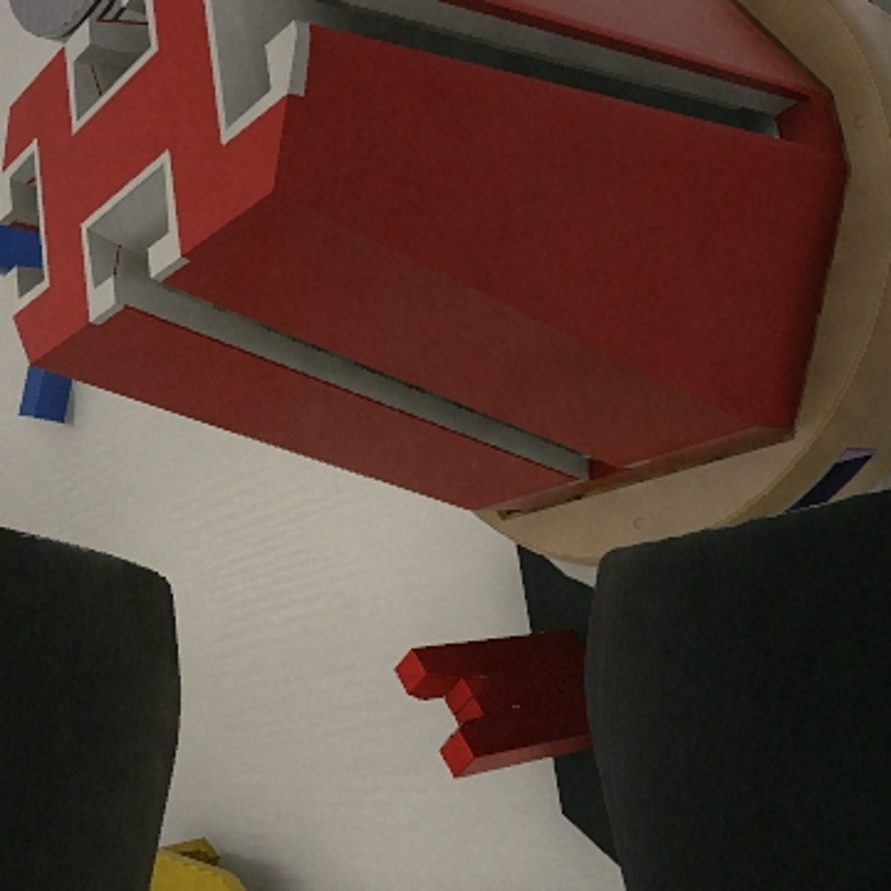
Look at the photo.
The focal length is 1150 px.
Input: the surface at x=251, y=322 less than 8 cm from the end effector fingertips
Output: Yes.
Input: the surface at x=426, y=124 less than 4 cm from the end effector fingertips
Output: Yes.
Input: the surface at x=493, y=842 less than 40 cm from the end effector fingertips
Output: Yes.
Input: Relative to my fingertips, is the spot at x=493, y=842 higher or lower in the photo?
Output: Lower.
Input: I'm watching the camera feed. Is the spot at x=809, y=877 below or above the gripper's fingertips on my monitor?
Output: Below.
